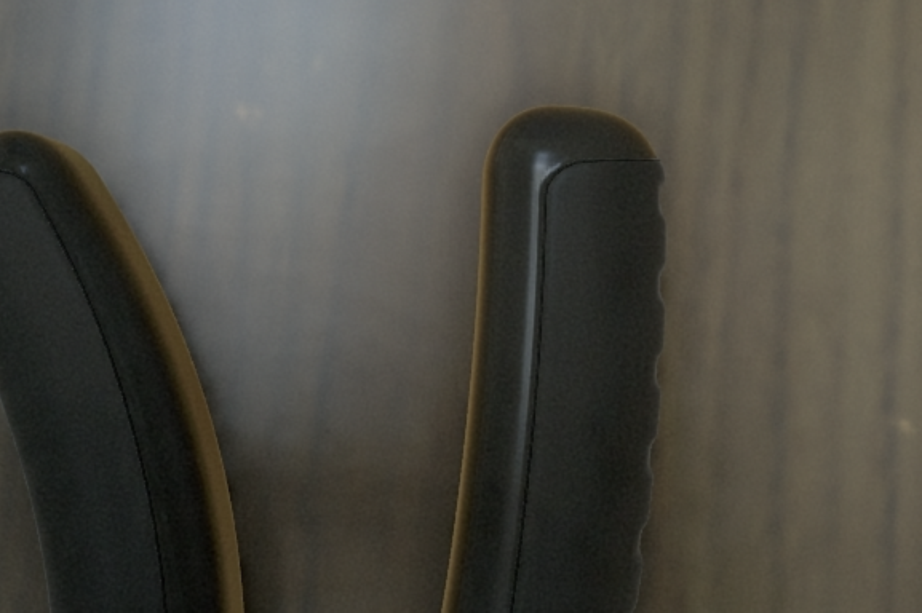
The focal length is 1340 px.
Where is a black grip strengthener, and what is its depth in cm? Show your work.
Pixel: (37, 299)
Edge pixels: (5, 410), (188, 349)
Size in the image = sqrt((188 - 5)^2 + (410 - 349)^2) = 193 px
True size: about 2.1 cm
Distance = focal length * true size / size in the image = 1340 * 2.1 / 193 = 14.6 cm
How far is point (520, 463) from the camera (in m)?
0.144
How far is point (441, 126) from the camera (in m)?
0.166
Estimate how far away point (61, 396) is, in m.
0.142
